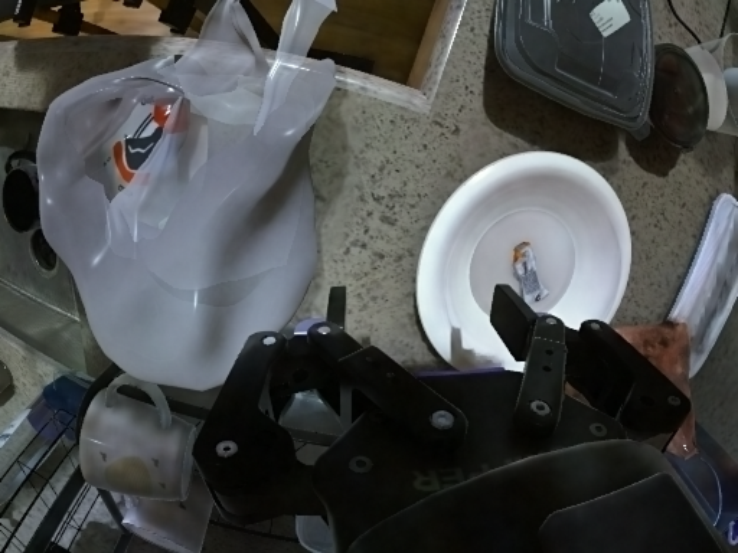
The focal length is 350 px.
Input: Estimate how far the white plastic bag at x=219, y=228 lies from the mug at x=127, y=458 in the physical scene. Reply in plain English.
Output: They're about 22.1 cm apart.
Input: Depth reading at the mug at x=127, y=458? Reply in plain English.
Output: About 22.3 cm.
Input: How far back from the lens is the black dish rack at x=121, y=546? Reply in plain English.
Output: Depth: 26.7 cm.
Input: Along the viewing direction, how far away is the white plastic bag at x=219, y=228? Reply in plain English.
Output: It's 21.0 cm away.
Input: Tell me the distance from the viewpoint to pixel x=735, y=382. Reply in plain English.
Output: Maybe 31.6 cm.
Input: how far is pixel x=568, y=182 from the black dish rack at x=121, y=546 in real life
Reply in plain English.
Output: Somewhere around 64.7 cm.
